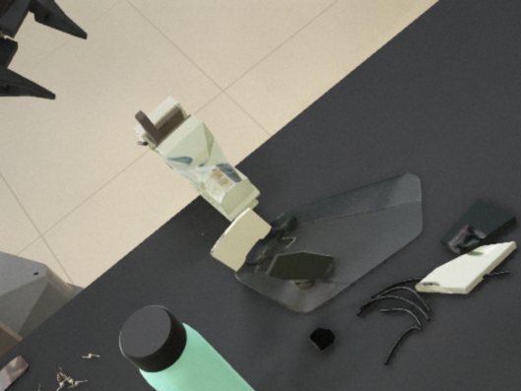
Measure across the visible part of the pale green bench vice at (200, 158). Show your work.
Real size ≈ 16.3 cm
Endpoints: (148, 115), (257, 204)
Apparent size = √((257 - 148)² + (204 - 115)²) = 141 px
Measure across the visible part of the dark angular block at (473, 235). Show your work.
Real size ≈ 6.6 cm
Endpoints: (457, 254), (498, 208)
Apparent size = √((498 - 457)² + (254 - 208)²) = 62 px
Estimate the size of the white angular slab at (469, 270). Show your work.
Real size ≈ 9.9 cm
Endpoints: (428, 292), (513, 249)
Apparent size = √((513 - 428)² + (292 - 249)²) = 95 px
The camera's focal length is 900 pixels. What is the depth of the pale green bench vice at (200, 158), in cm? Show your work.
Distance from the camera = focal length · real size / apparent size = 900 · 16.3 / 141 = 104.0 cm
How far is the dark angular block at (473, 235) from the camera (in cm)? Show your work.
Distance from the camera = focal length · real size / apparent size = 900 · 6.6 / 62 = 95.8 cm
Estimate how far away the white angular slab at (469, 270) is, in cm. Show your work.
Distance from the camera = focal length · real size / apparent size = 900 · 9.9 / 95 = 93.8 cm
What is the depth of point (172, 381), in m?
0.755
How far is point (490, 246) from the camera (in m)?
0.932
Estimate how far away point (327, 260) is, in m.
0.983
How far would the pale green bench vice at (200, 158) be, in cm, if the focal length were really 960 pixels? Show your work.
Distance from the camera = focal length · real size / apparent size = 960 · 16.3 / 141 = 111.0 cm
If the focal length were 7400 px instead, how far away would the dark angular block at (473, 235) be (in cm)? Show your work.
Distance from the camera = focal length · real size / apparent size = 7400 · 6.6 / 62 = 787.7 cm
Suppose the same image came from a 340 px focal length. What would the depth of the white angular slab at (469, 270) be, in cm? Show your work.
Distance from the camera = focal length · real size / apparent size = 340 · 9.9 / 95 = 35.4 cm
